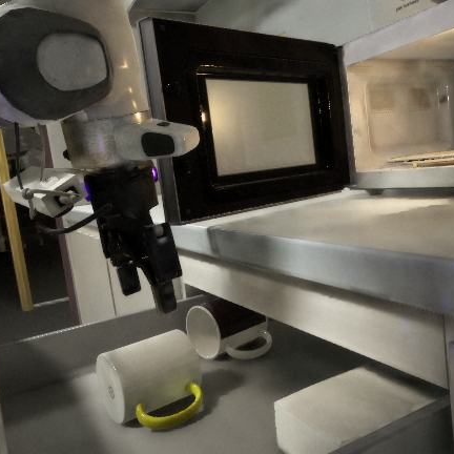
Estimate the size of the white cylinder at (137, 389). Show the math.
Physical span ≈ 12.1 cm
Edge pixels: (102, 401), (201, 369)
Span in the image = √((201 − 102)² + (401 − 369)²) = 104 px
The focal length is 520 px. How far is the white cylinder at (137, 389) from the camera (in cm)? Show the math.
Distance from the camera = focal length × physical span ÷ span in the image = 520 × 12.1 ÷ 104 = 60.5 cm
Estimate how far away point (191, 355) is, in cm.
61.1
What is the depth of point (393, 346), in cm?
43.0
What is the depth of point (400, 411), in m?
0.44
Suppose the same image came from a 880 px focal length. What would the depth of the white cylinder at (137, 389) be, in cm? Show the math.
Distance from the camera = focal length × physical span ÷ span in the image = 880 × 12.1 ÷ 104 = 102.4 cm
